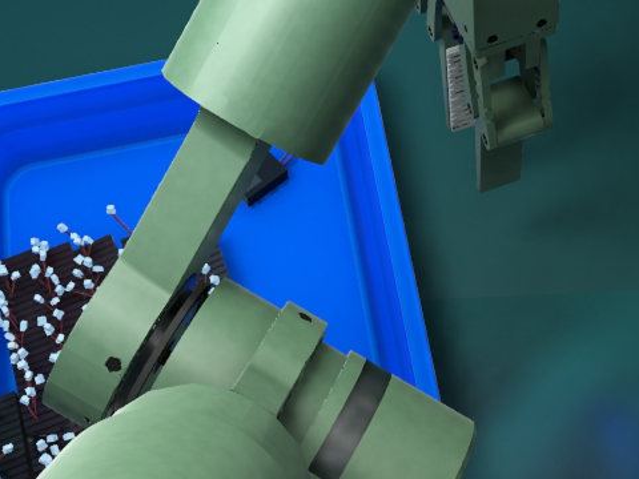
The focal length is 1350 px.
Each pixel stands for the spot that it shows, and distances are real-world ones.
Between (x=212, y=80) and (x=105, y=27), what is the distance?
50.2 cm

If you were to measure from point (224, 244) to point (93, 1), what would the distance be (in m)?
0.220

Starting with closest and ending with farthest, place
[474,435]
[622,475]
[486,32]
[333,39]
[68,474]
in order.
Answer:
[68,474] < [333,39] < [474,435] < [486,32] < [622,475]

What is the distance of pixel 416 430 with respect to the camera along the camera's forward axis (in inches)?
17.24

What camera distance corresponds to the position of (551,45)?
0.846 m

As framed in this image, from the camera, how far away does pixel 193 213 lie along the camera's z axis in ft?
1.424

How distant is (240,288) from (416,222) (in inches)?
13.65

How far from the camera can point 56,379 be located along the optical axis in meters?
0.438

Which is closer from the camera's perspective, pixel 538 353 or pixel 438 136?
pixel 538 353

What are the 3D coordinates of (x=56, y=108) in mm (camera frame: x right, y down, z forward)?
(-161, -80, 828)

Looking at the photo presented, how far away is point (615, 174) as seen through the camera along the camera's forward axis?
2.602 feet

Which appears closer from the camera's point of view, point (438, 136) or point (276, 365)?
point (276, 365)

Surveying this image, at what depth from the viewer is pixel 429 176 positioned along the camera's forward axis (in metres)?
0.810

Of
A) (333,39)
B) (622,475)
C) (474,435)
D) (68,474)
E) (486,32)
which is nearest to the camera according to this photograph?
(68,474)

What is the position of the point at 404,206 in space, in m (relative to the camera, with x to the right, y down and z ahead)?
(0.050, -0.019, 0.801)

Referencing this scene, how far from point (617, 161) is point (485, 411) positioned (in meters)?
0.179

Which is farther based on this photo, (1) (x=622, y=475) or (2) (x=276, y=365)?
(1) (x=622, y=475)

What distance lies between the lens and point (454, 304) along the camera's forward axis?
0.764 meters

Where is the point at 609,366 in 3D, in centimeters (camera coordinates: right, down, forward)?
(15.9, 7.0, 73.3)

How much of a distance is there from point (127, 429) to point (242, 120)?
0.118m

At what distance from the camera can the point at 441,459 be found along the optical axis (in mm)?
434

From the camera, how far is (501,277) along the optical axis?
769mm

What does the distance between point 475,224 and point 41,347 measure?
0.258 meters
